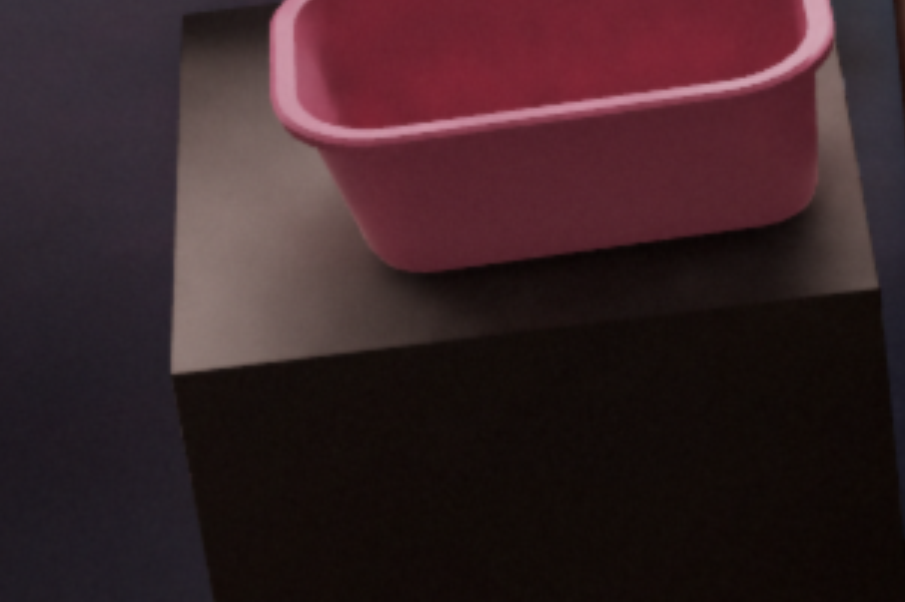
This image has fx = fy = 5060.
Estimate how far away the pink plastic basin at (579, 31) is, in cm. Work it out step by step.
True span ≈ 31.6 cm
Edge pixels: (291, 131), (829, 56)
Apparent span = sqrt((829 - 291)^2 + (131 - 56)^2) = 543 px
Distance from the camera = focal length * true span / apparent span = 5060 * 31.6 / 543 = 294.5 cm
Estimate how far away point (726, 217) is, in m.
3.02
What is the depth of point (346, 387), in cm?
298.1
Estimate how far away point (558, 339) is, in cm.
297.5
